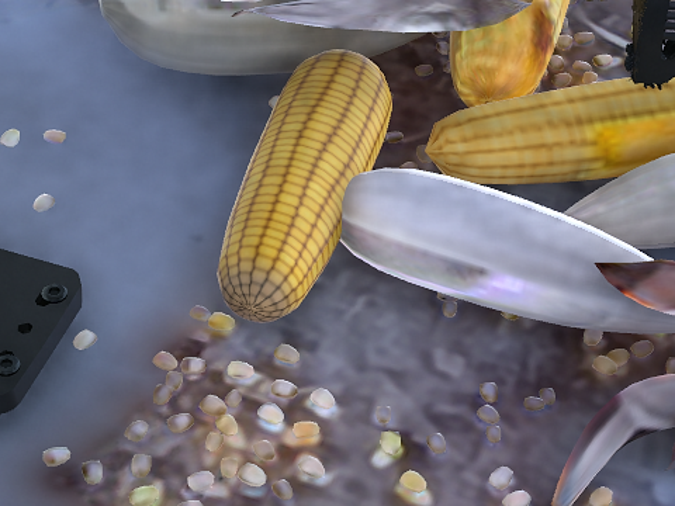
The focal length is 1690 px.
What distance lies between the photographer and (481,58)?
72.4 centimetres

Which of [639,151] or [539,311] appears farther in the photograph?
[639,151]

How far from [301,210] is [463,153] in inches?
3.43

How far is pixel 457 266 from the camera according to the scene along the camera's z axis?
64.6 cm

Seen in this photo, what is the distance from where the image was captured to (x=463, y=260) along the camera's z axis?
25.41 inches

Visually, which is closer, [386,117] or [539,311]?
[539,311]

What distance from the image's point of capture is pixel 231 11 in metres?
0.723

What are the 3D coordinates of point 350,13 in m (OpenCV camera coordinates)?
(0.005, -0.098, 0.691)

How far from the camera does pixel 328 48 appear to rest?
0.749 m

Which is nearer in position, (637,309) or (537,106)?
(637,309)

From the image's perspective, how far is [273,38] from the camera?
2.410ft

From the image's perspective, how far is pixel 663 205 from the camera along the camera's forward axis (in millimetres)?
674

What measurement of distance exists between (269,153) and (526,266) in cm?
11.2

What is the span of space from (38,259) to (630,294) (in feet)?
0.733

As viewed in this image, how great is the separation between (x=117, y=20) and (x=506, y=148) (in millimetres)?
176

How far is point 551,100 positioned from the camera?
27.83 inches

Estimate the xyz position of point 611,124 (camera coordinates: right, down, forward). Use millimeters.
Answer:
(114, -53, 703)
